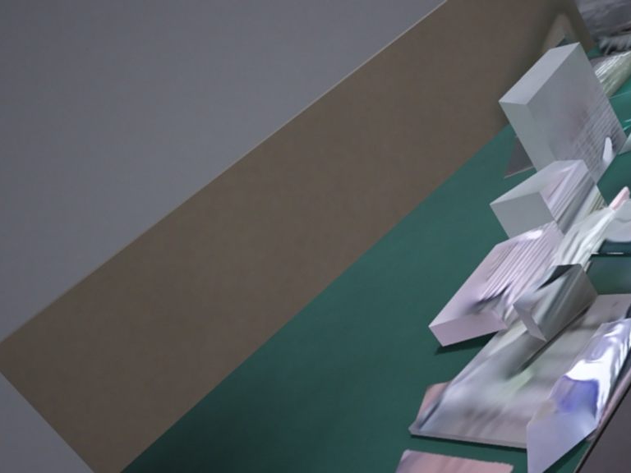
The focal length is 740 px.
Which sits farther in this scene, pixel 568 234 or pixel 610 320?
pixel 568 234

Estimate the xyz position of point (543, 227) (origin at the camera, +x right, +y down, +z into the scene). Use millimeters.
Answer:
(455, -17, 1453)

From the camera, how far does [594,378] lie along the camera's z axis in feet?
3.398

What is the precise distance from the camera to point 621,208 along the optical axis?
1.419 meters

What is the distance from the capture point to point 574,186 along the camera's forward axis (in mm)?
1458

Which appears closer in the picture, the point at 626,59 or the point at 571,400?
the point at 571,400

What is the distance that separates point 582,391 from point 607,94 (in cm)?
122.1

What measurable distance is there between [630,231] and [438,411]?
0.490 meters

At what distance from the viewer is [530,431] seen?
100.7 cm

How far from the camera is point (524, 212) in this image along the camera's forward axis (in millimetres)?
1496

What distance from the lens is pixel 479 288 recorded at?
4.611 feet

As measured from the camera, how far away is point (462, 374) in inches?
50.45

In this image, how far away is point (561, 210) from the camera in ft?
4.806

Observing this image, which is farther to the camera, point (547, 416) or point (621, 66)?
point (621, 66)

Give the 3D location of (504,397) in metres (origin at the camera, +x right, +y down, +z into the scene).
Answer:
(0.300, 0.255, 1.162)

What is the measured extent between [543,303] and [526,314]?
3.4 centimetres

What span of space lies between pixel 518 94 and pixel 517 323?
534 millimetres
